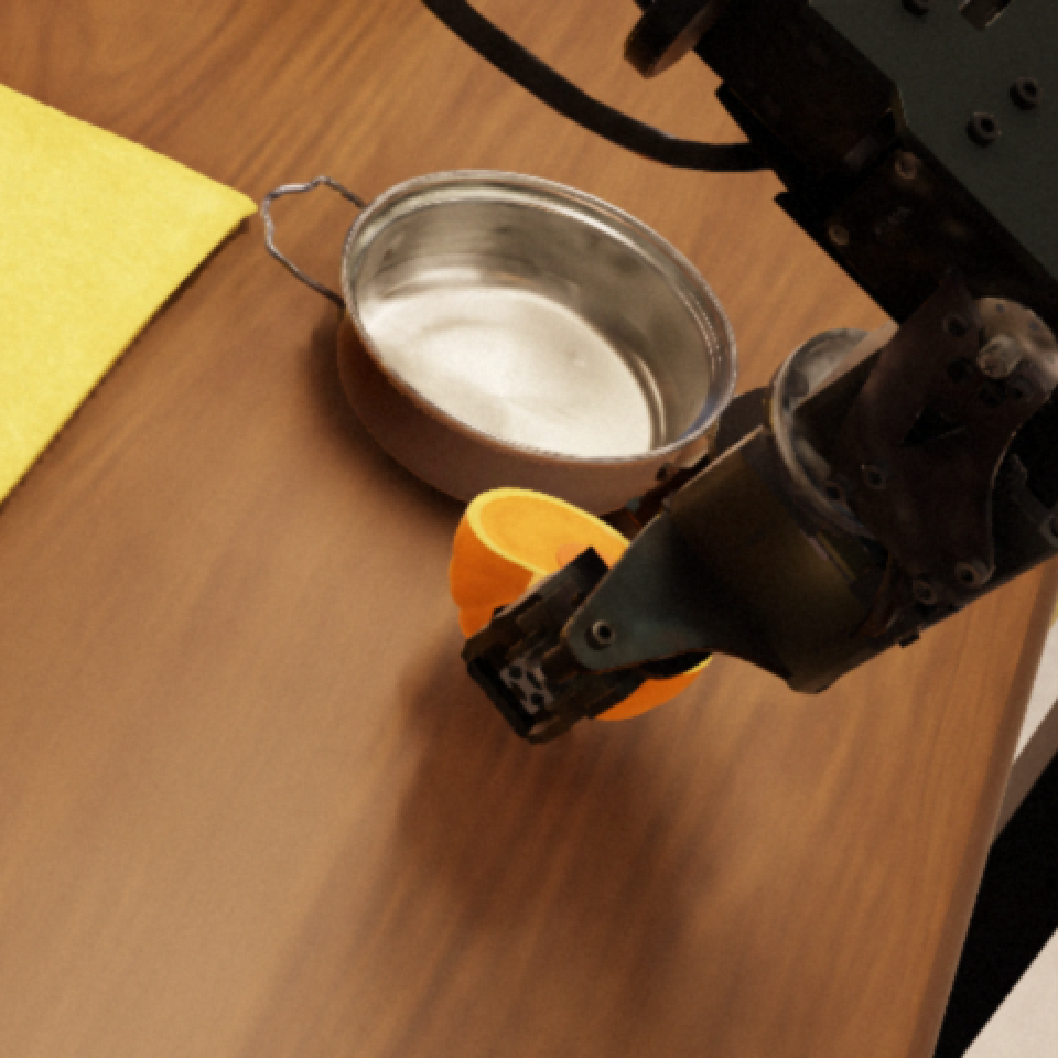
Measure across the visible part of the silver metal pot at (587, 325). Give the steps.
True span ≈ 9.7 cm
Opposite edges: (337, 342), (736, 342)
Span in pixels = 736 - 337 = 399 px
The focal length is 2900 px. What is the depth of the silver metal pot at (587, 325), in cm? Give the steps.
Distance from the camera = focal length · true span / span in pixels = 2900 · 9.7 / 399 = 70.5 cm
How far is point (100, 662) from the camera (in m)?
0.607
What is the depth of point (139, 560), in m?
0.630
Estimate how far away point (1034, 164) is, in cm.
46.0
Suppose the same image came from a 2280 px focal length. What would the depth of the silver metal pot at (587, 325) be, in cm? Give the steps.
Distance from the camera = focal length · true span / span in pixels = 2280 · 9.7 / 399 = 55.4 cm
